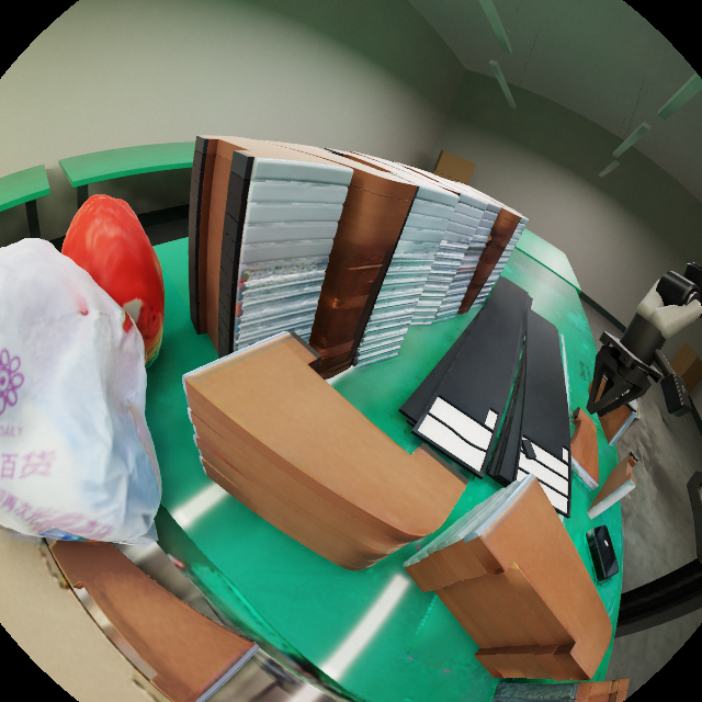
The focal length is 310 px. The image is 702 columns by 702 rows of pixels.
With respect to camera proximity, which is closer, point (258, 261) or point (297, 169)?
point (297, 169)

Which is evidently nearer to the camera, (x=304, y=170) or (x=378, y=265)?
(x=304, y=170)

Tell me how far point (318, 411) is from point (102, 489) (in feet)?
0.430

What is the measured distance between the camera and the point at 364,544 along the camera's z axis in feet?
0.510

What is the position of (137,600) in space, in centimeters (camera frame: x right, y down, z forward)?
(-14.6, 17.0, 12.2)

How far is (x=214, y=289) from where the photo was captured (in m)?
0.291

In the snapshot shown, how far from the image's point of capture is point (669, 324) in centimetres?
21.7

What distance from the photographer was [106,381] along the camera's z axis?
15.7 centimetres

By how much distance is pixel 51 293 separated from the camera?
11.9cm

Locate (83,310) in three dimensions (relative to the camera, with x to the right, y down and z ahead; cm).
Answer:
(-17.1, -2.6, 14.2)

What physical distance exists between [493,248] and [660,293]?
30.9 cm

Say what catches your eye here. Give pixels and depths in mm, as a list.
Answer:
- red bag (117, 245): 191 mm
- wooden block (556, 574): 129 mm

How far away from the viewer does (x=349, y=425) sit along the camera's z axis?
165mm

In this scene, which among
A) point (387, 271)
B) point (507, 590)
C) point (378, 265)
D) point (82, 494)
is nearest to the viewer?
point (82, 494)

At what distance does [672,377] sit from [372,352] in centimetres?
37.3

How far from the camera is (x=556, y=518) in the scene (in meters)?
0.163

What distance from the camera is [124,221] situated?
20.5cm

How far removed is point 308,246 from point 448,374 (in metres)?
0.263
